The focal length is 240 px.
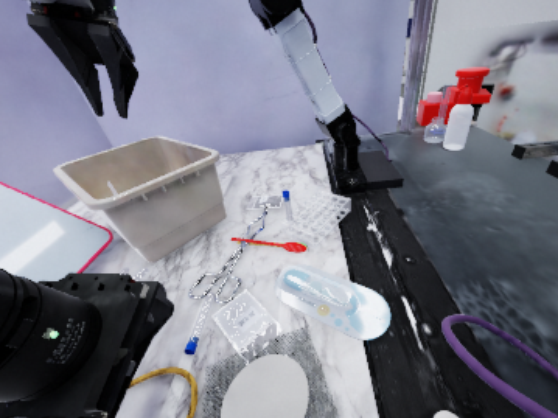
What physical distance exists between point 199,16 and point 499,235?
906 mm

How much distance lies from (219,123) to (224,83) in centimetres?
13.2

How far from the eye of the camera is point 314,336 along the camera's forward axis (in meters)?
0.293

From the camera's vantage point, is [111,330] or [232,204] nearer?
[111,330]

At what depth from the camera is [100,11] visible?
34.5cm

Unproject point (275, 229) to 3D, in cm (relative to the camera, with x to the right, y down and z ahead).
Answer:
(0.2, 4.0, 48.5)

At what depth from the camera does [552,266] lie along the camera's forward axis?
0.290 metres

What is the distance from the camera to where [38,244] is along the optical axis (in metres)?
0.442

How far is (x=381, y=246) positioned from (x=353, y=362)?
0.647 feet

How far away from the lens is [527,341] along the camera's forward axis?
0.754 ft

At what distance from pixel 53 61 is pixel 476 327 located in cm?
117.3

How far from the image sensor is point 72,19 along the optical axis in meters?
0.314

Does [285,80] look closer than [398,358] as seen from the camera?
No

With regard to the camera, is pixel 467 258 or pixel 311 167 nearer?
pixel 467 258

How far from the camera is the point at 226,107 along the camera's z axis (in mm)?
846

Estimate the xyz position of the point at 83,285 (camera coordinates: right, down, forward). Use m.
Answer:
(-0.146, 0.058, 0.207)

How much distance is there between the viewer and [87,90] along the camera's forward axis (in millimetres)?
378
